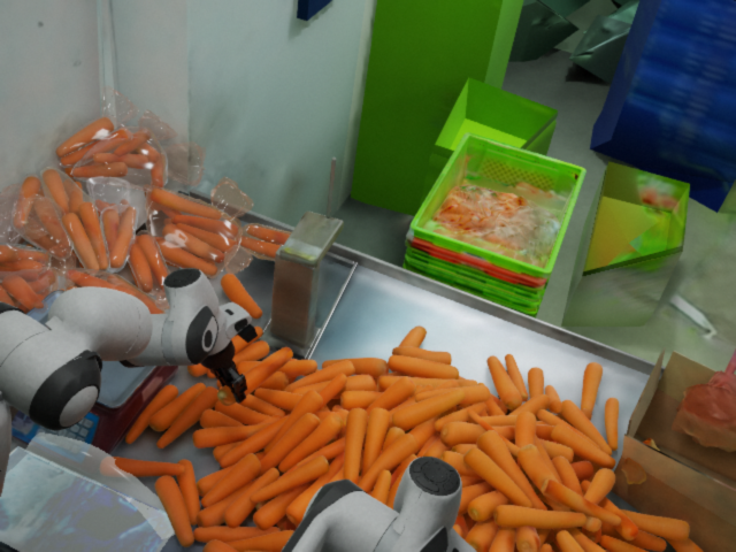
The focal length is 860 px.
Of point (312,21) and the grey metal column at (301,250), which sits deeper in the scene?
point (312,21)
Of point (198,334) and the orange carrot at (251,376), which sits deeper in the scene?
orange carrot at (251,376)
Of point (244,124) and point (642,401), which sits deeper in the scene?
point (244,124)
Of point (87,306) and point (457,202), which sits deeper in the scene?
point (457,202)
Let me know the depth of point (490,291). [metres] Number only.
2.44
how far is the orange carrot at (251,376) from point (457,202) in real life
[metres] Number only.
1.01
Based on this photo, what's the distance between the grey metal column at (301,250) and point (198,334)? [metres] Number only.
0.50
